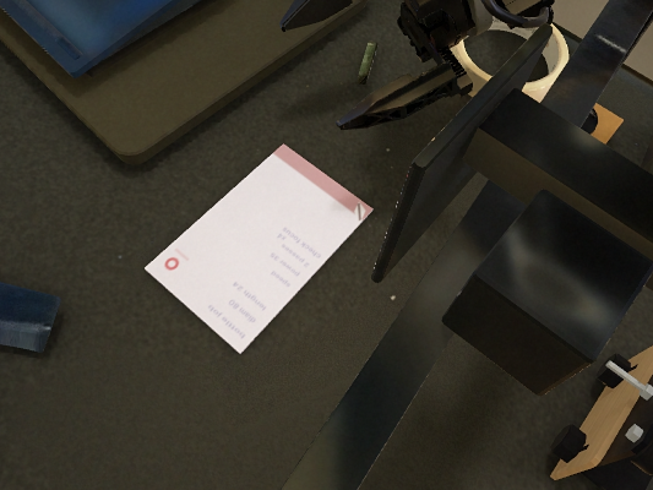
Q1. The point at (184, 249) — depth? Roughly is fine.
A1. approximately 43 centimetres

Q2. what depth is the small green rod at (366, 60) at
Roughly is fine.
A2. approximately 51 centimetres

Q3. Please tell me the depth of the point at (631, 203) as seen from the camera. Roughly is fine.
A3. approximately 21 centimetres

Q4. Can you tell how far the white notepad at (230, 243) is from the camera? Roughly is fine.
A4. approximately 44 centimetres

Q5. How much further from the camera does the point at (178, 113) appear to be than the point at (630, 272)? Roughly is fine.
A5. approximately 27 centimetres

